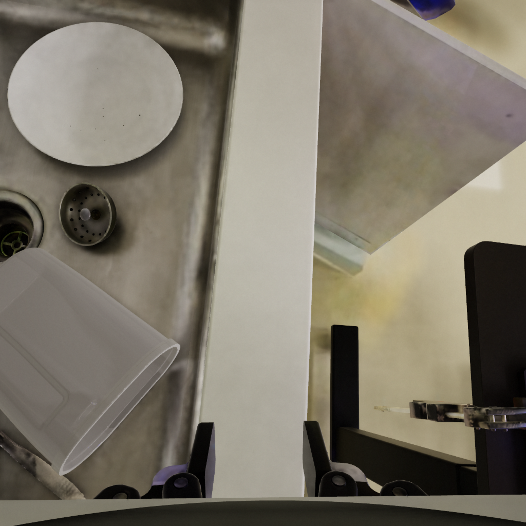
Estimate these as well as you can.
> How should the TCP move vertically in its camera image, up or down, to point straight at the sink stopper at [98, 212]?
1. down 2. up
2. up
> From the tips of the fingers, how far forward along the approach axis is the table knife at [71, 492]?
1. 1.8 inches 2. 5.6 inches 3. 9.9 inches 4. 3.1 inches
3. 9.9 inches
> Please tell me the depth of the translucent grey container at [58, 396] as seen from the camera.
1. 16.5 inches 2. 26.6 inches 3. 10.2 inches
1. 16.5 inches
> Give the distance from the end effector fingertips to the point at [488, 455].
1. 14.0 inches 2. 6.4 inches 3. 30.5 inches
1. 14.0 inches
